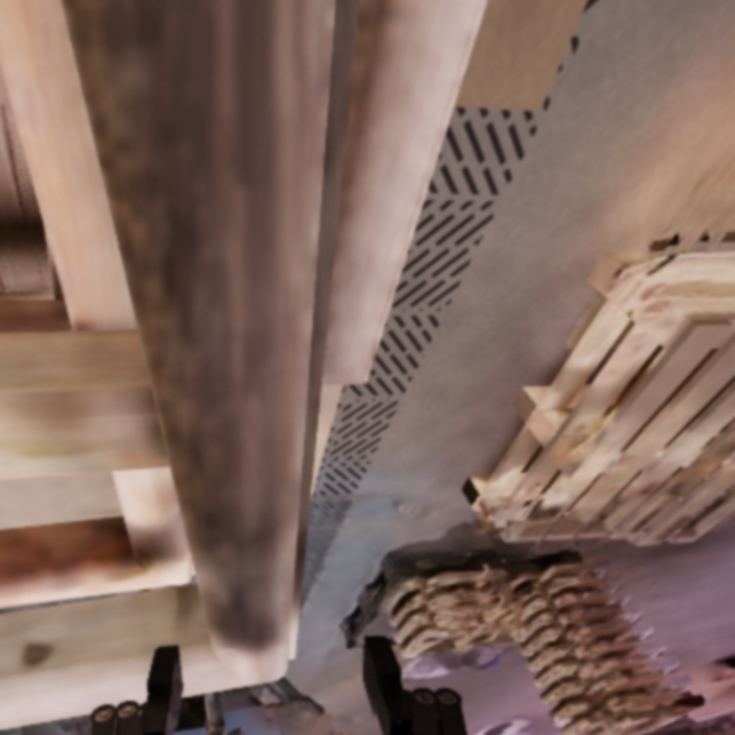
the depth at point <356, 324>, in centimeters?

About 23.7 centimeters

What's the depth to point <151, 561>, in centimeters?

About 23.5 centimeters

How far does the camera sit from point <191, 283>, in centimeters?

About 7.2 centimeters

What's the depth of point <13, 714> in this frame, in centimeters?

About 13.8 centimeters

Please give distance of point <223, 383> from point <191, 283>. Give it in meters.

About 0.018 meters

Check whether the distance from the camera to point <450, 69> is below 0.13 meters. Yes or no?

No

